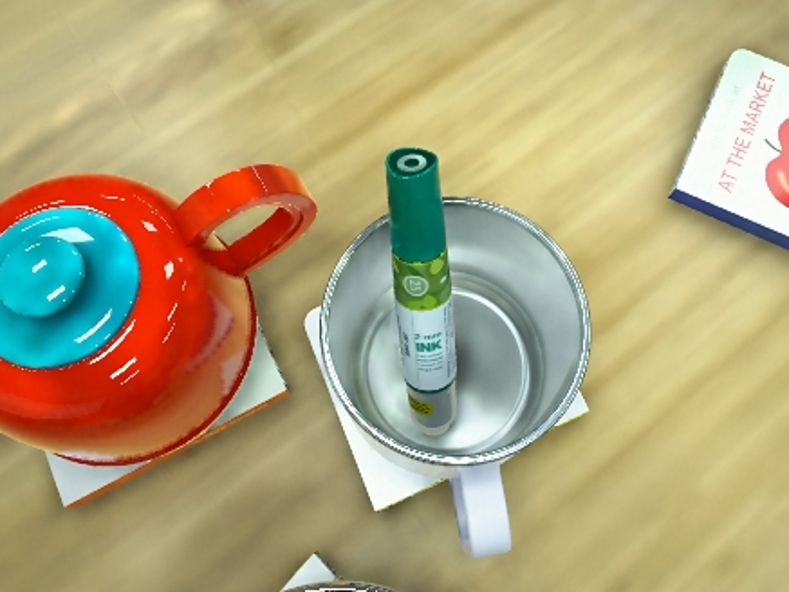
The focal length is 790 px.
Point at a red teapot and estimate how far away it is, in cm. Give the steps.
Pixel: (203, 345)
Endpoints: (77, 173), (92, 465)
Span in pixels = sqrt((92 - 77)**2 + (465 - 173)**2) = 292 px
True span ~ 11.0 cm
Distance from the camera = focal length * true span / span in pixels = 790 * 11.0 / 292 = 29.8 cm
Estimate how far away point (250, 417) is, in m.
0.35
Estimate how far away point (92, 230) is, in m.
0.28
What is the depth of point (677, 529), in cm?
33.7
